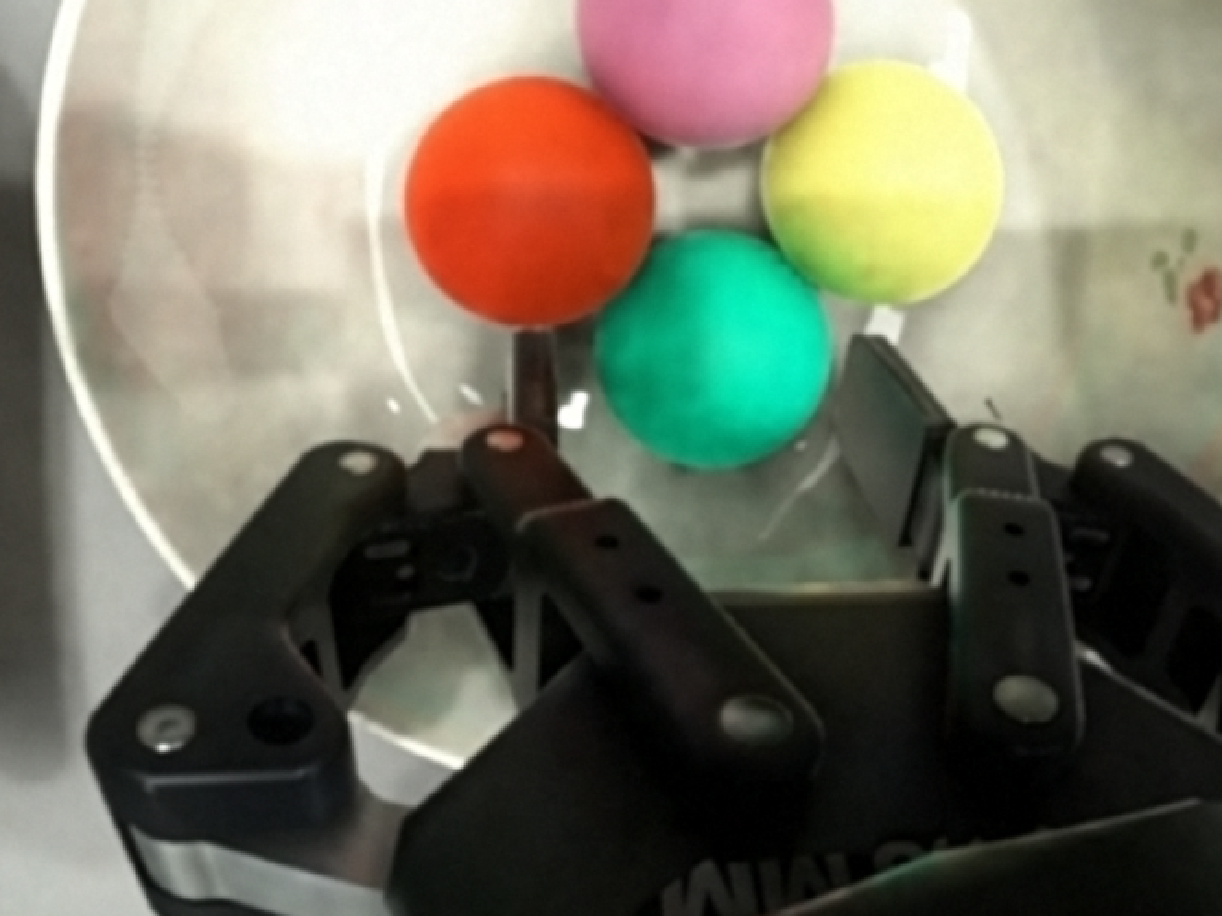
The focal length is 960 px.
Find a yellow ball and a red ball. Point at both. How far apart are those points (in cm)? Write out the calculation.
Yellow ball: pixel (885, 140), depth ≈ 12.9 cm
Red ball: pixel (509, 231), depth ≈ 13.2 cm
Gap across the image ≈ 5.6 cm
Depth gap = 13.2 − 12.9 = 0.3 cm
Straight-line distance = √(gap across the image² + depth gap²) = √(5.6² + 0.3²) = 5.6 cm
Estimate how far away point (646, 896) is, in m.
0.062
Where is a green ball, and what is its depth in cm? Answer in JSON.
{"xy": [714, 321], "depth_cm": 14.1}
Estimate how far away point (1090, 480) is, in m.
0.114
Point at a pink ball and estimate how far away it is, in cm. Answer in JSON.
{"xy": [686, 56], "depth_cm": 12.3}
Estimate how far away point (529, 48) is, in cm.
16.1
